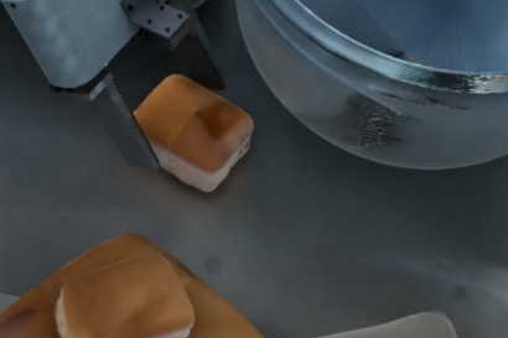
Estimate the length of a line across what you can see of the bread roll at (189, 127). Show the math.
True span ≈ 8.5 cm
Edge pixels: (149, 95), (234, 164)
Apparent span = √((234 - 149)² + (164 - 95)²) = 109 px
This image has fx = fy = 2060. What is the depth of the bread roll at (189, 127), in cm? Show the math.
Depth = focal length · true span / apparent span = 2060 · 8.5 / 109 = 160.6 cm
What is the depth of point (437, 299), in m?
1.578
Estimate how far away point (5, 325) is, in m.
1.413
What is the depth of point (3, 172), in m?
1.585
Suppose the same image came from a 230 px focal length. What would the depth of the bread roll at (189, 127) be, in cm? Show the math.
Depth = focal length · true span / apparent span = 230 · 8.5 / 109 = 17.9 cm
